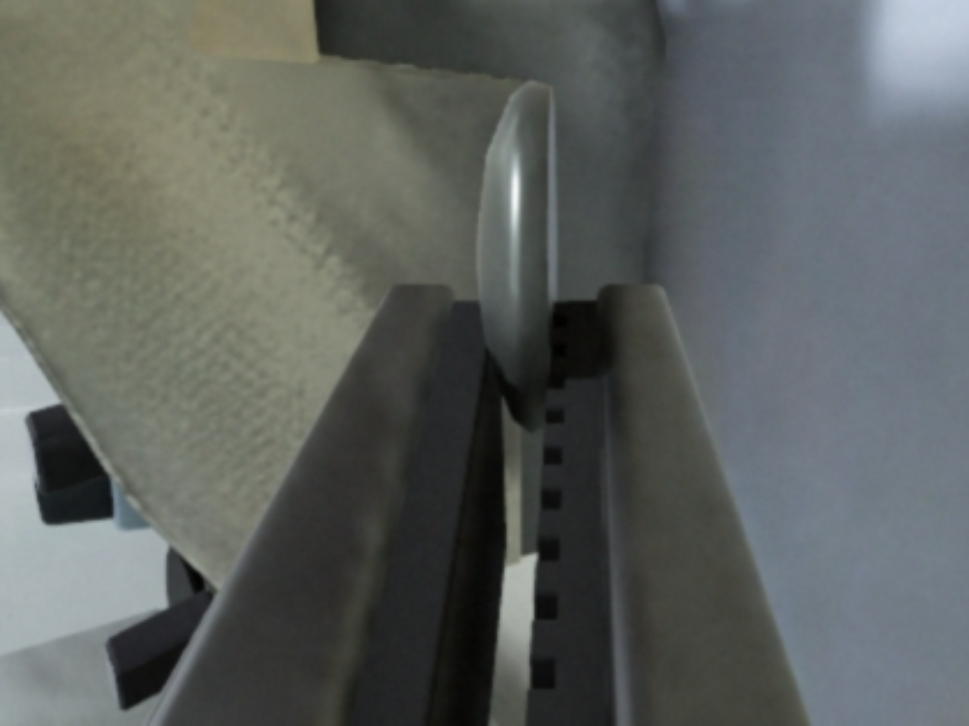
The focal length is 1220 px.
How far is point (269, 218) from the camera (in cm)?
17.2
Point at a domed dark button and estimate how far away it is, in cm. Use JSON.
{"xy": [528, 156], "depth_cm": 6.9}
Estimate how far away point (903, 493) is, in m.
0.164
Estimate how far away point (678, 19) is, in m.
0.192
